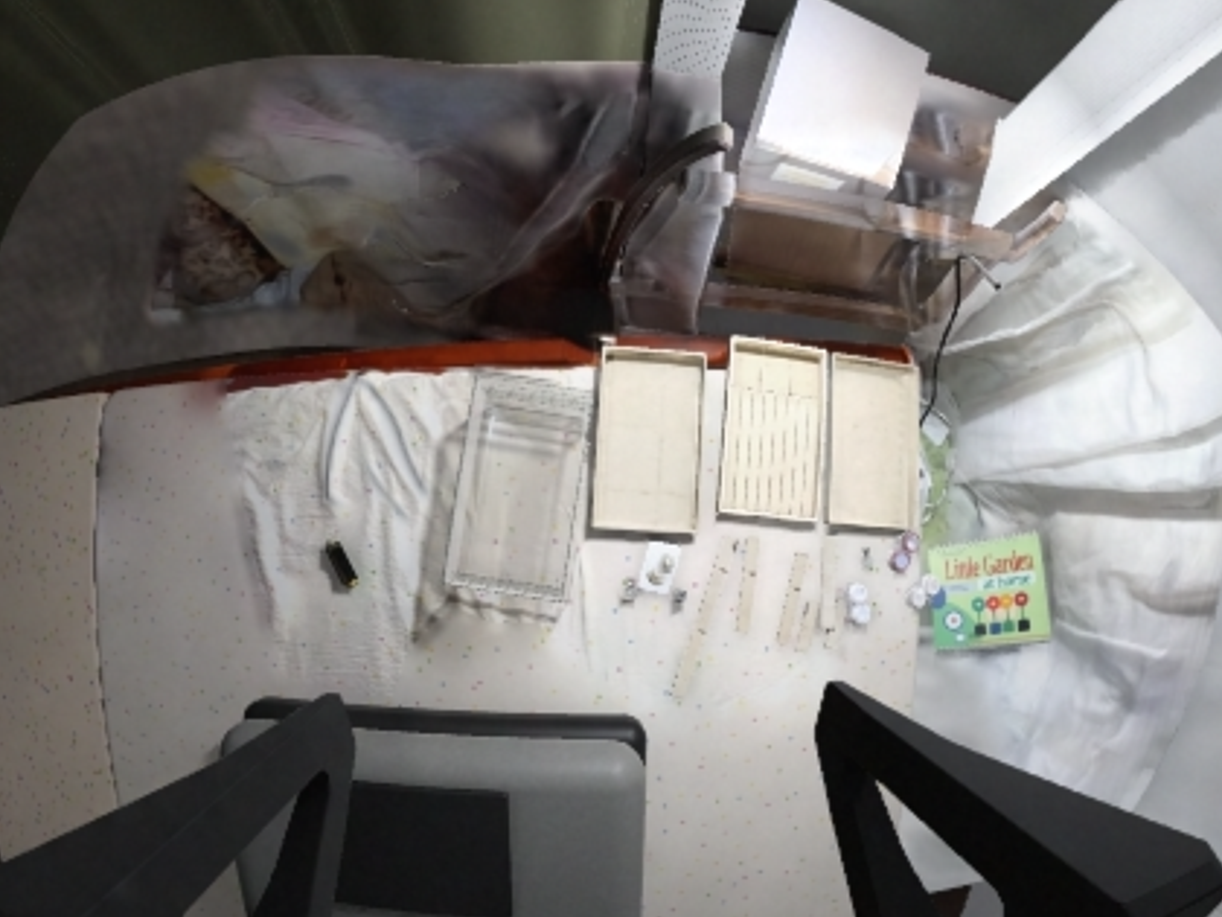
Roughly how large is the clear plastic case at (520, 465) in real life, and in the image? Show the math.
Physical size ~ 24.1 cm
Edge pixels: (501, 593), (534, 381)
Size in pixels = sqrt((534 - 501)**2 + (593 - 381)**2) = 215 px
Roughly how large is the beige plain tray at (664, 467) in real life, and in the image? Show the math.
Physical size ~ 23.0 cm
Edge pixels: (645, 532), (655, 349)
Size in pixels = sqrt((655 - 645)**2 + (532 - 349)**2) = 183 px
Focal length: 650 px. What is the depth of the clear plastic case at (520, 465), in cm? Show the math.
Distance from the camera = focal length * physical size / size in pixels = 650 * 24.1 / 215 = 72.9 cm
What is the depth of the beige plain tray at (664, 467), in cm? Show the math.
Distance from the camera = focal length * physical size / size in pixels = 650 * 23.0 / 183 = 81.7 cm
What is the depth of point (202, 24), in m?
0.464
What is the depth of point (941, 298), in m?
0.678
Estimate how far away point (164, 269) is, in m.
1.066
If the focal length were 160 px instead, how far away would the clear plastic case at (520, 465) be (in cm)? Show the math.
Distance from the camera = focal length * physical size / size in pixels = 160 * 24.1 / 215 = 17.9 cm
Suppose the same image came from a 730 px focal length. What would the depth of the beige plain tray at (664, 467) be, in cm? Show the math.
Distance from the camera = focal length * physical size / size in pixels = 730 * 23.0 / 183 = 91.7 cm
